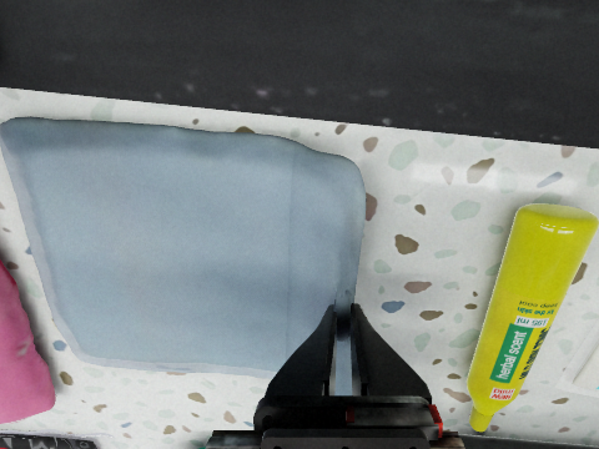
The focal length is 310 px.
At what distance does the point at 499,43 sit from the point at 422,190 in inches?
3.53

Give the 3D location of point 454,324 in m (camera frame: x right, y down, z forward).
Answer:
(0.128, 0.082, 0.237)

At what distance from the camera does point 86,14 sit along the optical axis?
18.3 centimetres

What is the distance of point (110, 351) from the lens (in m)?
0.295

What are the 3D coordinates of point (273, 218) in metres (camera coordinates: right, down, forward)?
(-0.015, -0.004, 0.207)

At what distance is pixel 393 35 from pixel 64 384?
424 mm

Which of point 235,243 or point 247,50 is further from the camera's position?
point 235,243

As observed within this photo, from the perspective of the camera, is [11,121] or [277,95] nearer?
[277,95]

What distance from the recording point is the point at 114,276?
0.256 metres

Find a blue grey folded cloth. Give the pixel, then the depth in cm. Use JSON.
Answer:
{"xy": [210, 268], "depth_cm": 23.9}

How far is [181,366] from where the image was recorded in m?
0.294

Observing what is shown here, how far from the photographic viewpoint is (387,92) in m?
0.172

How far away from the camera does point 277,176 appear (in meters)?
0.194

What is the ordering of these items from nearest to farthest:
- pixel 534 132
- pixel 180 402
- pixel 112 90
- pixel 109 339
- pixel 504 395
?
1. pixel 534 132
2. pixel 112 90
3. pixel 504 395
4. pixel 109 339
5. pixel 180 402

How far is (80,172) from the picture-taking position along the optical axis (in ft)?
0.725

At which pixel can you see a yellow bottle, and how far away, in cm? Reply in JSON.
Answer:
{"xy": [513, 333], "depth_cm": 19.6}

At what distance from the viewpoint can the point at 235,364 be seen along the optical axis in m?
0.282

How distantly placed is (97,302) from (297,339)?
0.537 feet

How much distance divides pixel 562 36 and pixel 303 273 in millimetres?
200
